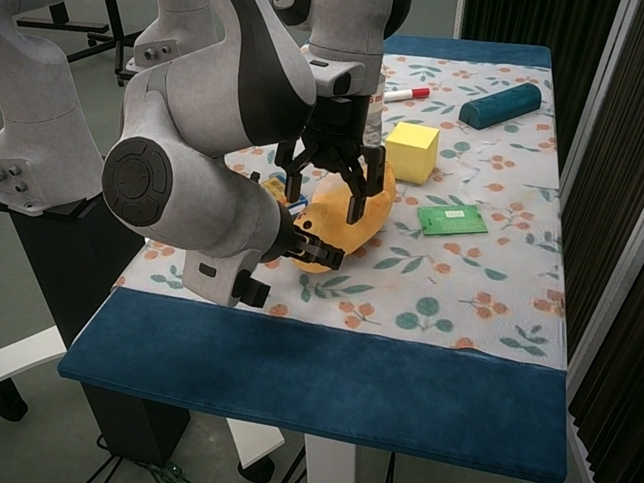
Operator: Work out how far the yellow cube located at (x=410, y=164) is from the green packet located at (x=441, y=221). Answer in meters. Digits only.
Robot: 0.125
Operator: the green packet located at (x=441, y=221) further from lens than the teal block located at (x=507, y=99)
Yes or no?
Robot: No.
Operator: Now determine: the yellow cube located at (x=410, y=164) or the spot at (x=547, y=302), which is farther from the camera?
Robot: yellow cube located at (x=410, y=164)
Operator: What is the true 3D distance from the spot at (x=458, y=112) to the spot at (x=547, y=302), in meters? Digits only.
Robot: 0.538
Operator: What's the distance between the spot at (x=121, y=255) and the teal block located at (x=507, y=99), in meters? Digits only.
Robot: 0.774
